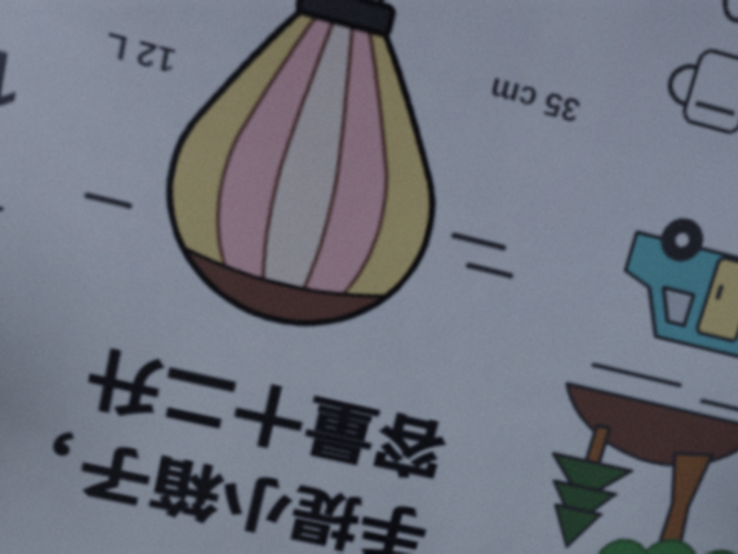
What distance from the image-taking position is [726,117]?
0.162m

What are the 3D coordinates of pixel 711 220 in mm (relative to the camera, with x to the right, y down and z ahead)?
(95, -16, 166)

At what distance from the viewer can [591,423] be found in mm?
174

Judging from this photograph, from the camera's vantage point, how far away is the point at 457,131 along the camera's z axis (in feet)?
0.533

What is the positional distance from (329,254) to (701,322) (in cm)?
10.7

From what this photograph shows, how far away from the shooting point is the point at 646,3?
0.158 m

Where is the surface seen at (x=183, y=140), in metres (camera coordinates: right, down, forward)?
(-0.048, -0.036, 0.163)

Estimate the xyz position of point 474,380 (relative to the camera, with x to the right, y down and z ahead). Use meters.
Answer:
(0.030, 0.029, 0.172)

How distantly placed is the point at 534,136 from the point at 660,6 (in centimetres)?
4.7

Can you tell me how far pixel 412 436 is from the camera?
0.174m

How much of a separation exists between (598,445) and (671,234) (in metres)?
0.063

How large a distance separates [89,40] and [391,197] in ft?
0.284

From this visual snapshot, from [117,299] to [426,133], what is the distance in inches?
3.72

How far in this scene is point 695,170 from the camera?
6.45 inches

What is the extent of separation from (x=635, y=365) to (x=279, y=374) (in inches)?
3.97

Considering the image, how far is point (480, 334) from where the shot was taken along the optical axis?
0.170m

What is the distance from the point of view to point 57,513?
17.7 centimetres

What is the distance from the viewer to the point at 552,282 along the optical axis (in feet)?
0.551
